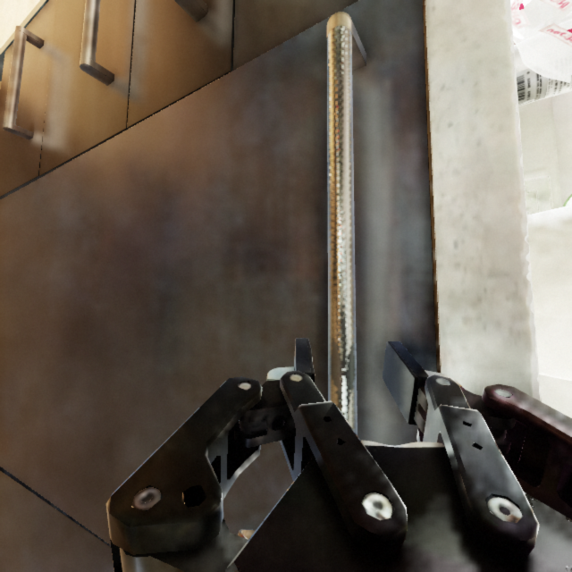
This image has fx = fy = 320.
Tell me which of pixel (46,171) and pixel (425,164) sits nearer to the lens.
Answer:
pixel (425,164)
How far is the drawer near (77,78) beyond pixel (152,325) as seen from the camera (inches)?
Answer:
5.9
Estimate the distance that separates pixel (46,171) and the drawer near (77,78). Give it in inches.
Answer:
5.4
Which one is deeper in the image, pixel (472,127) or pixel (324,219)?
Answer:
pixel (324,219)
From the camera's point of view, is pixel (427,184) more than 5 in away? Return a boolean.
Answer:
True
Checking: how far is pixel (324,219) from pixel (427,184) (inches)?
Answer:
2.5
